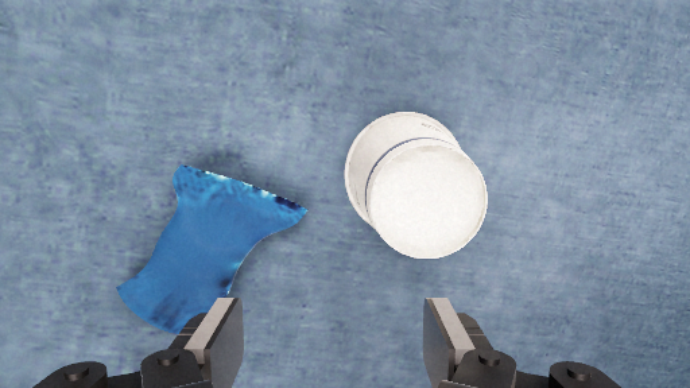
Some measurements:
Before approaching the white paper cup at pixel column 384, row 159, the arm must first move 22 millimetres right and 45 millimetres up.
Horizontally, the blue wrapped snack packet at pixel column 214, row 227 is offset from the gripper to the left.
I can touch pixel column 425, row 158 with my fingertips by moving 40 millimetres right, 46 millimetres up and 79 millimetres forward.
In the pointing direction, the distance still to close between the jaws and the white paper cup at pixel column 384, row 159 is 77 millimetres.
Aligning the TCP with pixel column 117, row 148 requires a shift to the left.
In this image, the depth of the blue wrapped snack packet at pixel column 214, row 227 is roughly 293 millimetres.
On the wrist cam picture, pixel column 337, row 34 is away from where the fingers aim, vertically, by 109 millimetres up.
